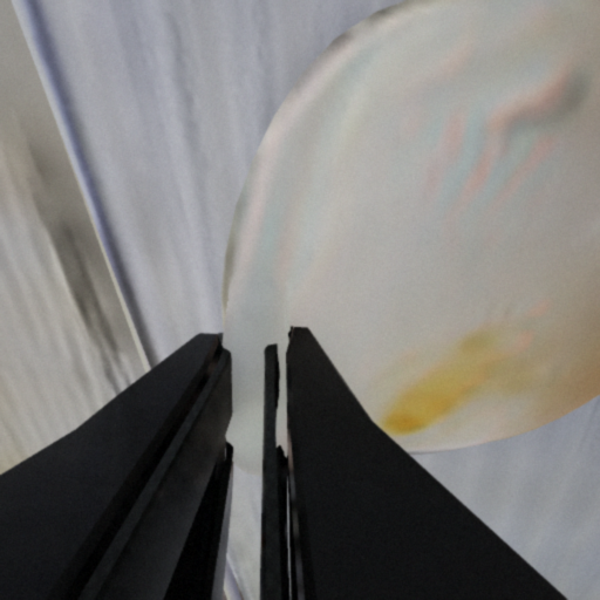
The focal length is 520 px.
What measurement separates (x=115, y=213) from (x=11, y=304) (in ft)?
0.942

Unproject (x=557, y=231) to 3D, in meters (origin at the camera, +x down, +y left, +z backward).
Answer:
(-0.013, -0.047, -0.094)

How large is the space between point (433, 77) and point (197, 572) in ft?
0.250

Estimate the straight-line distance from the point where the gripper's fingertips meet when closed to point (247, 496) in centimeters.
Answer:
11.3

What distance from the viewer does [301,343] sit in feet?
0.228

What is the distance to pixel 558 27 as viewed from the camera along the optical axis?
0.250 feet

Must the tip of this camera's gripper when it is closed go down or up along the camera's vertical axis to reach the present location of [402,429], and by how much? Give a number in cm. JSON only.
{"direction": "down", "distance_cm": 1.9}

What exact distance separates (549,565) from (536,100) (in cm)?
17.3

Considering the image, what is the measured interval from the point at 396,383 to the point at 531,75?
6.2 centimetres

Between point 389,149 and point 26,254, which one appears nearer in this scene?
point 389,149

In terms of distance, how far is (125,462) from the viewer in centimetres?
4.1

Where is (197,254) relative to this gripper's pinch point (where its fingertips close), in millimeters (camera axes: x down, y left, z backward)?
(-22, 18, -37)

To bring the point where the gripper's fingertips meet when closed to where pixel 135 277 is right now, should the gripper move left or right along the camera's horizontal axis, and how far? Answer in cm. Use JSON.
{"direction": "left", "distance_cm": 3.3}

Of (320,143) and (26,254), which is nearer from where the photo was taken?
(320,143)

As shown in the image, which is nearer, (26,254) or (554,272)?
(554,272)

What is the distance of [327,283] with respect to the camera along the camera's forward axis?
83 mm

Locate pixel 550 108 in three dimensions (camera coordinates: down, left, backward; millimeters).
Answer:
(-30, -40, -82)

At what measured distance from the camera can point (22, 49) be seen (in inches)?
9.69

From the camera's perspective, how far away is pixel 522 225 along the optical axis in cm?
9.3

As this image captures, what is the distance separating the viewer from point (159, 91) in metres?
0.097

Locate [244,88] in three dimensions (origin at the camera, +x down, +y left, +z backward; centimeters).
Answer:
(-3.9, 1.0, -9.5)

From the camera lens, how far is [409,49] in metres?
0.077

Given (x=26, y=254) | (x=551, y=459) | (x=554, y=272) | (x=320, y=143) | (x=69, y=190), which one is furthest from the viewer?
(x=26, y=254)

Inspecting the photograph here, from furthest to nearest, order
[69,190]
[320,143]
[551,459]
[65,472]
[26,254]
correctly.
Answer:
[26,254] > [69,190] > [551,459] > [320,143] > [65,472]

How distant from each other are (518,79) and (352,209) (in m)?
0.032

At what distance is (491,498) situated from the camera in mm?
165

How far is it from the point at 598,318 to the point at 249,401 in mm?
80
